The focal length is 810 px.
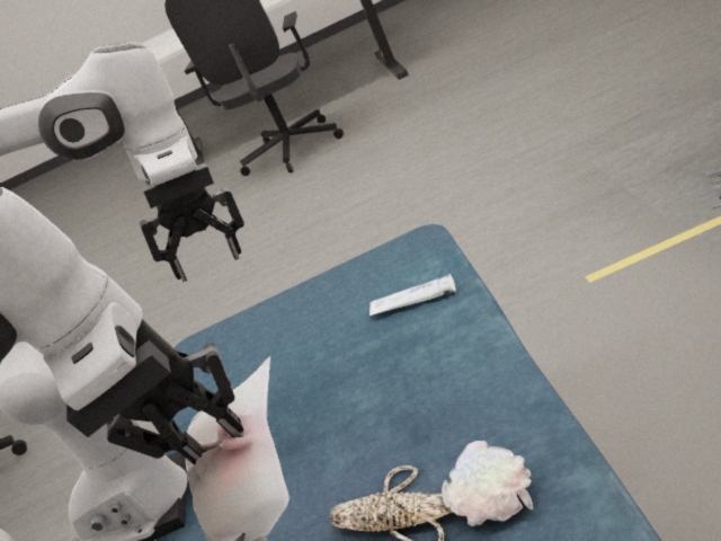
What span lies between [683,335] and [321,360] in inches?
48.65

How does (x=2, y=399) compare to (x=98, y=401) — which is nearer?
(x=98, y=401)

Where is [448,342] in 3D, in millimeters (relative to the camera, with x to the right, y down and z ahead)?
(161, 131, 1487)

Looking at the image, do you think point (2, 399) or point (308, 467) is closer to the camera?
point (2, 399)

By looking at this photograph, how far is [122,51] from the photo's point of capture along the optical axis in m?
1.048

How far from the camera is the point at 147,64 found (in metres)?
1.065

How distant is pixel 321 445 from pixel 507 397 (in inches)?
12.91

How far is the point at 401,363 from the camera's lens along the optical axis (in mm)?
1490

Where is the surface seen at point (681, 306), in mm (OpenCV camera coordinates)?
(955, 106, 2428)

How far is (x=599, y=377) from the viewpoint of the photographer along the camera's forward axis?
232.2 centimetres

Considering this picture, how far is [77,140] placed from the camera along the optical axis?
3.490 ft

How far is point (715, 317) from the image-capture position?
2334 mm

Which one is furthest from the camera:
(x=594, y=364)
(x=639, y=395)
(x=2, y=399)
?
(x=594, y=364)

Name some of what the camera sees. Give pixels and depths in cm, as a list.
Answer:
- white tube (412, 295): 160.8 cm
- pearly white ruffled ball (492, 497): 108.7 cm

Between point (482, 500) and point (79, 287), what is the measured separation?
64.0 cm

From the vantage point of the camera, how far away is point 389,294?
66.69 inches

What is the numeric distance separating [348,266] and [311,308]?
14.8cm

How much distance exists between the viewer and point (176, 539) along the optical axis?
1.345 m
